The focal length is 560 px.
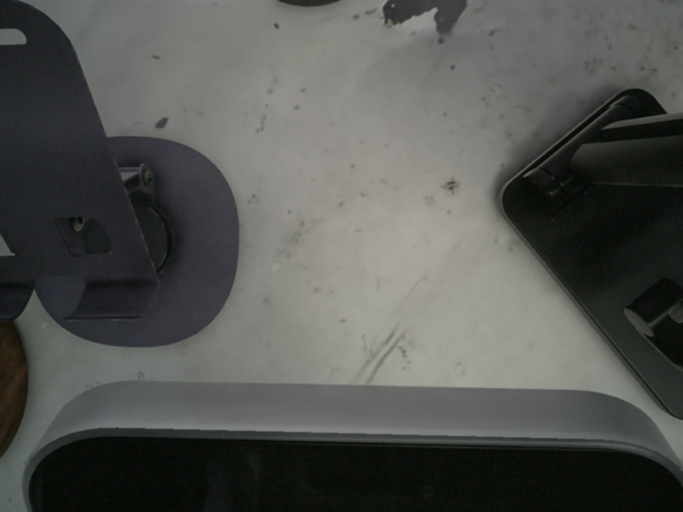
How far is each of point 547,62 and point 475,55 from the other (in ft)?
0.093

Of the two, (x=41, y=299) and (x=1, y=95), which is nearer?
(x=1, y=95)

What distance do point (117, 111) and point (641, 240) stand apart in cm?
21.0

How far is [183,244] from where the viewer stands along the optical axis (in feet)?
0.724

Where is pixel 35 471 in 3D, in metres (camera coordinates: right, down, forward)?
(-0.031, 0.022, 0.057)

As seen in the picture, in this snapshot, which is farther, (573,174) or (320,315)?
(320,315)

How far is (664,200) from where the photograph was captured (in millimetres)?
211

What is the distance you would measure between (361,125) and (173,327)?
4.32 inches

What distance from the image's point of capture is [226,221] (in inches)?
8.68

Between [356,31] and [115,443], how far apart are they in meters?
0.201

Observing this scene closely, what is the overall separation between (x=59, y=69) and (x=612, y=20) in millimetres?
204

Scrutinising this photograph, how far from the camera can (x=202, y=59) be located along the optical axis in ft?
0.730

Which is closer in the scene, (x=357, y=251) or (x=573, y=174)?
(x=573, y=174)

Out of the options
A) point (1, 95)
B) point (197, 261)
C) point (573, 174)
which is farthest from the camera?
point (197, 261)

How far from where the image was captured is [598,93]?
22.1cm

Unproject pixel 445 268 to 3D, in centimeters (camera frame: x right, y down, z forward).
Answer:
(4.1, 0.5, 22.1)

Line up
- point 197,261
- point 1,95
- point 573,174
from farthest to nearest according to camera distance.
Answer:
point 197,261, point 573,174, point 1,95

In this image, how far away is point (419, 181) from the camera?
22.1cm

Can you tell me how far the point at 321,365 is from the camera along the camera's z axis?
22.2 cm

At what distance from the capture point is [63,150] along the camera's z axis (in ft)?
0.433

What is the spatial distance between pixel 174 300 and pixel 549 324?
149 mm

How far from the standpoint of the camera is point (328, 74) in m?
0.222

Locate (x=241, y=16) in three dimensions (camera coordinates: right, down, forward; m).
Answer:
(-0.040, -0.096, 0.223)
